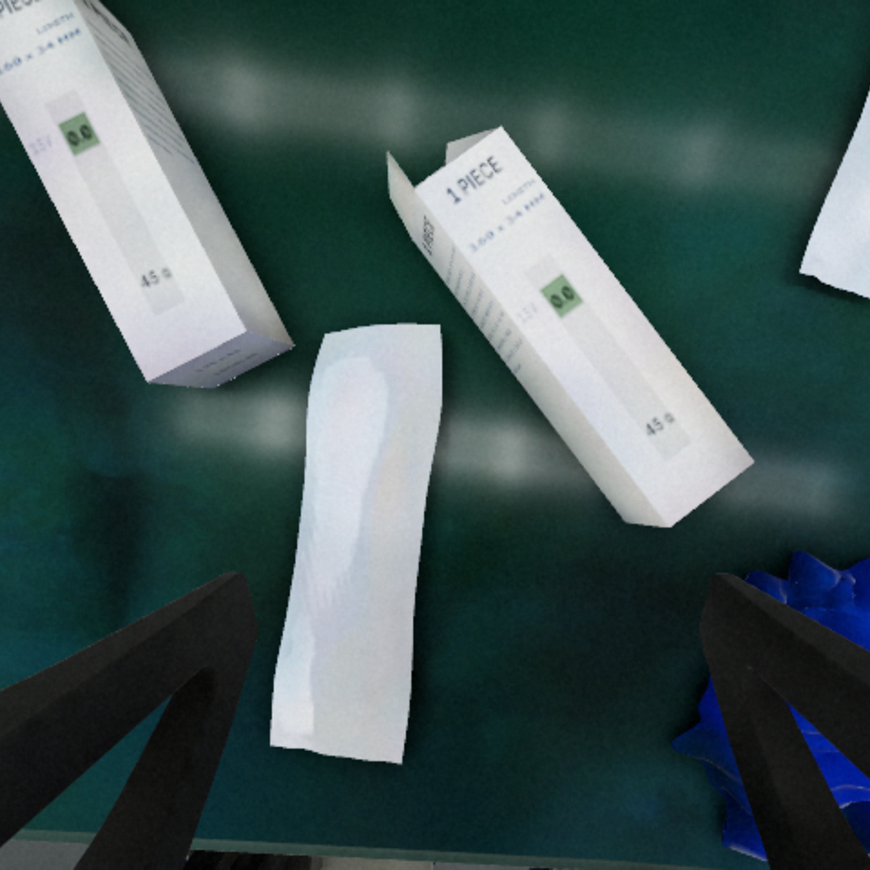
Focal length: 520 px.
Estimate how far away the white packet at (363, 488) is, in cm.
21.9
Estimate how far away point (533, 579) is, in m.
0.239
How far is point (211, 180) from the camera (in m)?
0.240
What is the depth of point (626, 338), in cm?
20.1
